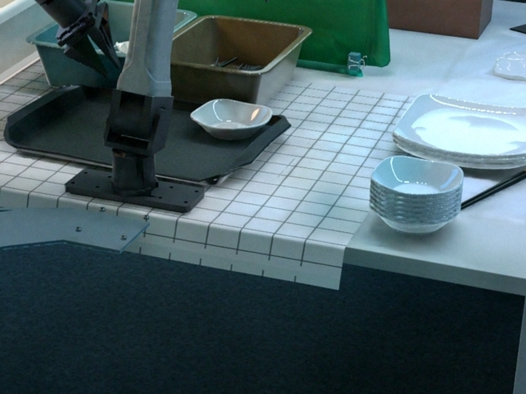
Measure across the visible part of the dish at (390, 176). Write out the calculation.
True size ≈ 12.7 cm
Opposite edges: (372, 171), (461, 185)
Size in the image = √((461 − 372)² + (185 − 171)²) = 90 px
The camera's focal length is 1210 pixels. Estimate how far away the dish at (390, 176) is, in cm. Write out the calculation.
Distance from the camera = focal length × true size / size in the image = 1210 × 12.7 / 90 = 170.7 cm
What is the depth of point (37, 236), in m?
1.662
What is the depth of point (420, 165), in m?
1.753
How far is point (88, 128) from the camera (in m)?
2.008
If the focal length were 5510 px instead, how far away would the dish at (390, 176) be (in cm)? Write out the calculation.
Distance from the camera = focal length × true size / size in the image = 5510 × 12.7 / 90 = 777.5 cm
